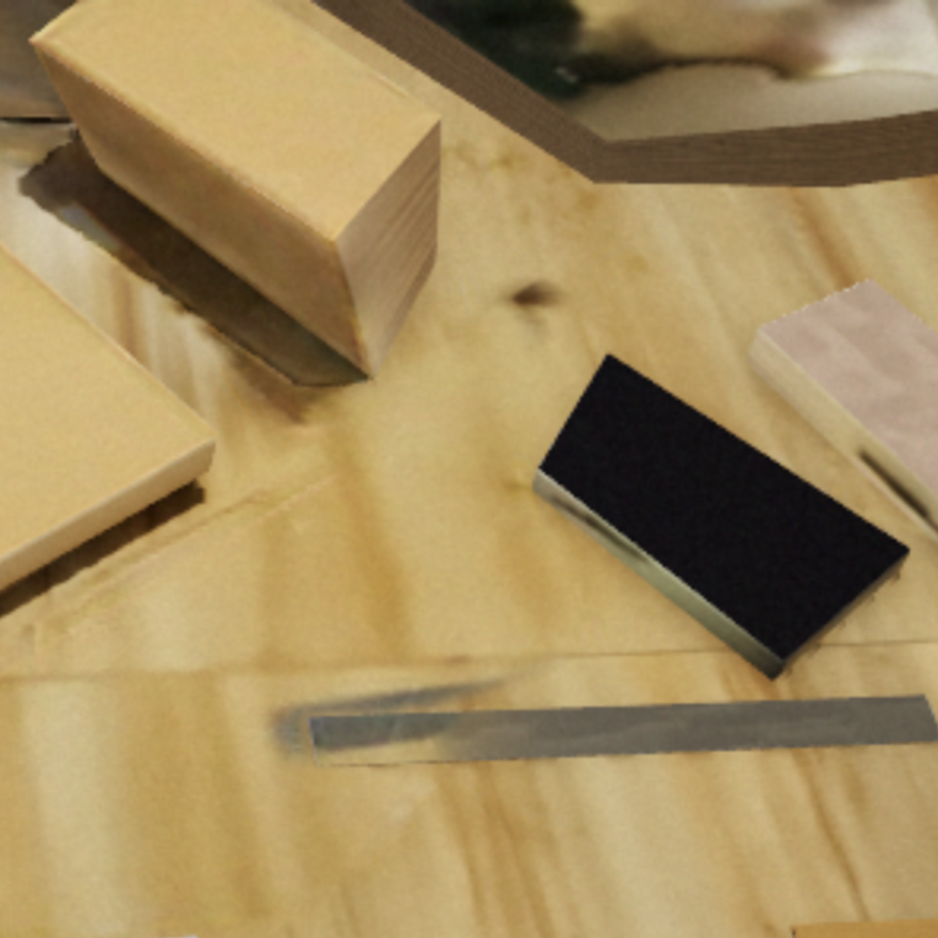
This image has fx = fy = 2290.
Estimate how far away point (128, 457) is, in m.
0.951
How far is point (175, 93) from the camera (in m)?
1.031
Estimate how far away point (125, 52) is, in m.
1.047
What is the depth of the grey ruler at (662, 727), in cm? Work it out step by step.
Actual size ~ 27.0 cm
Edges: (311, 742), (934, 717)
Size in the image = sqrt((934 - 311)**2 + (742 - 717)**2) = 624 px
Distance from the camera = focal length * actual size / size in the image = 2290 * 27.0 / 624 = 99.1 cm
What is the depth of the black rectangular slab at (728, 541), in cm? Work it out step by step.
Actual size ~ 15.1 cm
Edges: (559, 431), (846, 617)
Size in the image = sqrt((846 - 559)**2 + (617 - 431)**2) = 342 px
Distance from the camera = focal length * actual size / size in the image = 2290 * 15.1 / 342 = 101.1 cm
